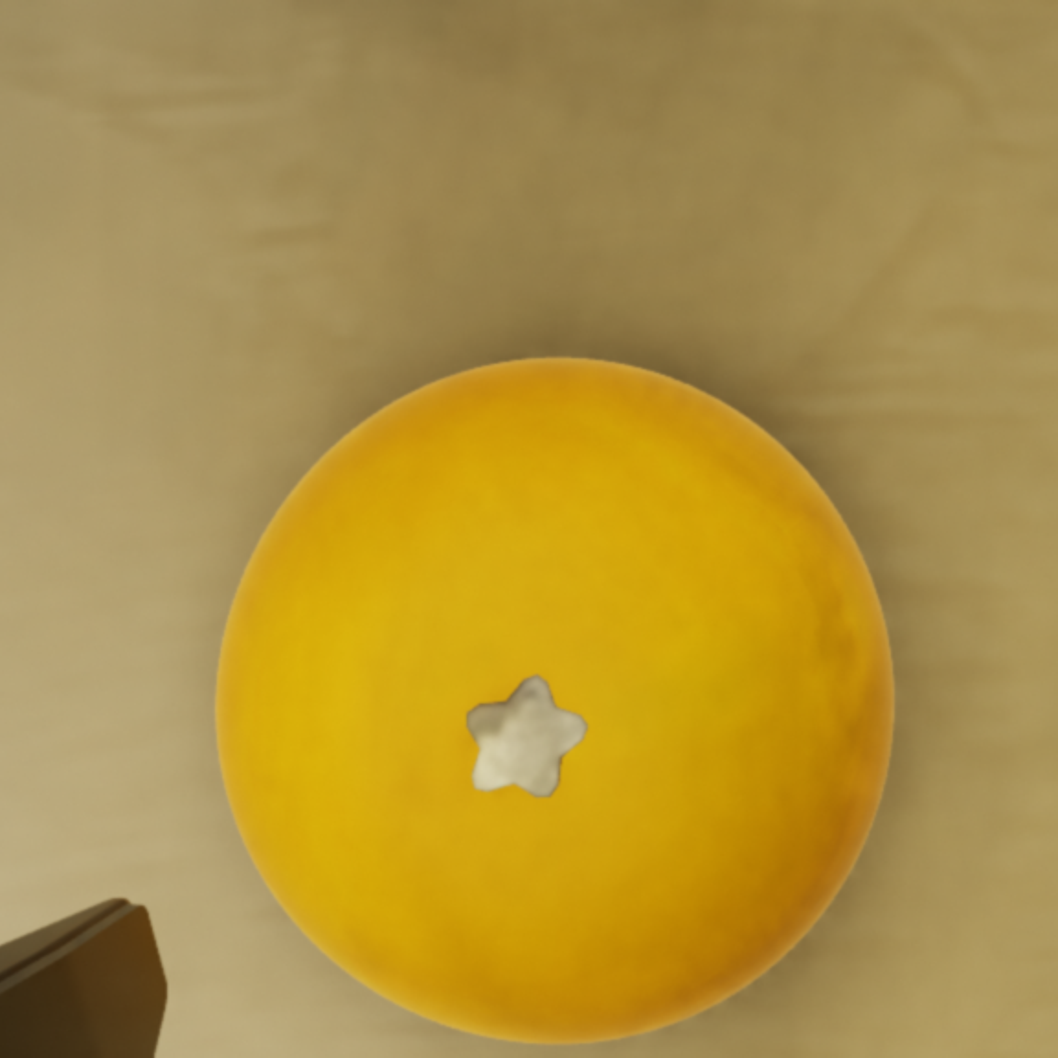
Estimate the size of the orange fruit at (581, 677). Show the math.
True size ≈ 7.1 cm
Edge pixels: (315, 944), (798, 461)
Apparent size = √((798 − 315)² + (944 − 461)²) = 683 px
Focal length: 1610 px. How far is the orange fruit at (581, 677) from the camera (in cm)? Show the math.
Distance from the camera = focal length × true size ÷ apparent size = 1610 × 7.1 ÷ 683 = 16.7 cm
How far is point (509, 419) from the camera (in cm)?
16.5
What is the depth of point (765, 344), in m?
0.217
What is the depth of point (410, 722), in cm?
15.7
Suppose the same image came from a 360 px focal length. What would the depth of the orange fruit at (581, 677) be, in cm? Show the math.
Distance from the camera = focal length × true size ÷ apparent size = 360 × 7.1 ÷ 683 = 3.7 cm
